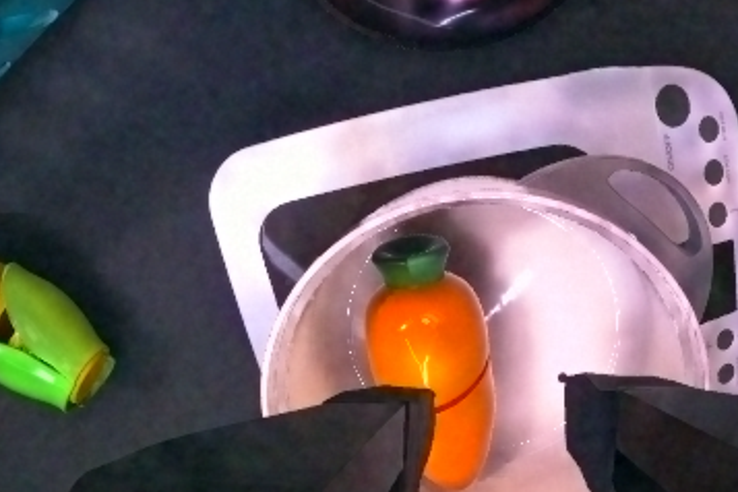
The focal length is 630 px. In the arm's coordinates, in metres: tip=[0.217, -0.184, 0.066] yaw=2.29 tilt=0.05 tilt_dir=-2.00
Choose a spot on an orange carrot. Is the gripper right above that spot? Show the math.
Orange carrot: pixel (472, 437)
Spot straight below the gripper: (484, 260)
Offset right in the picture ~ -0.003 m
Offset up in the picture ~ -0.045 m
Picture right, in the arm's axes = (cos(yaw), sin(yaw)) = (cos(2.29), sin(2.29)) = (-0.659, 0.752)
Picture up, in the arm's axes = (-sin(yaw), cos(yaw)) = (-0.752, -0.659)
Move = offset right * picture right + offset up * picture up = -0.003 * (-0.659, 0.752) + (-0.045) * (-0.752, -0.659) = (0.036, 0.027) m
Goal = tip + move = (0.217, -0.184) + (0.036, 0.027) = (0.253, -0.157) m
Length of the move = sqrt(0.036**2 + 0.027**2) = 0.045 m
Lined up (within 0.02 m)? 0.045 >= 0.02, so no
